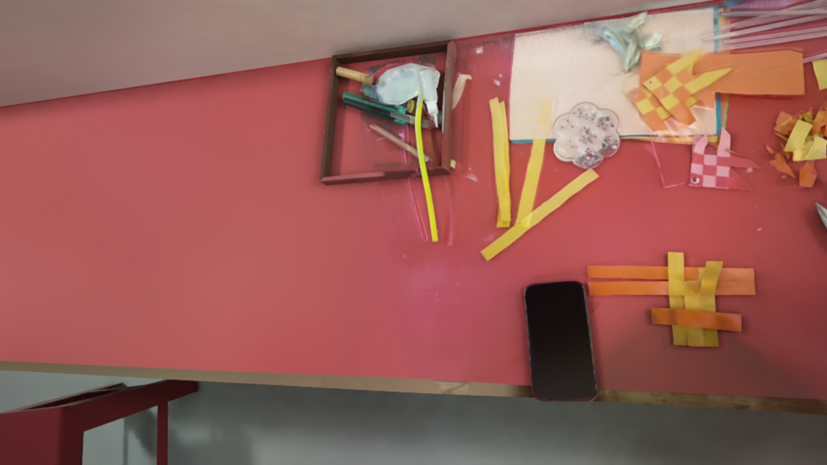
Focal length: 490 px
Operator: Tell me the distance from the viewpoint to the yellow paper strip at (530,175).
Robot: around 76.8 centimeters
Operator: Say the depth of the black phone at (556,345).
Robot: around 69.8 centimeters
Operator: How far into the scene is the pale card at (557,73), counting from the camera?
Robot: around 78.7 centimeters
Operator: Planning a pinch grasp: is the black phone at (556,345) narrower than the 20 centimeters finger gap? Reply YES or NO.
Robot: YES
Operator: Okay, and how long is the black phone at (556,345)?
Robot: around 16.9 centimeters
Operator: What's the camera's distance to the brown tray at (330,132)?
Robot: around 87.3 centimeters
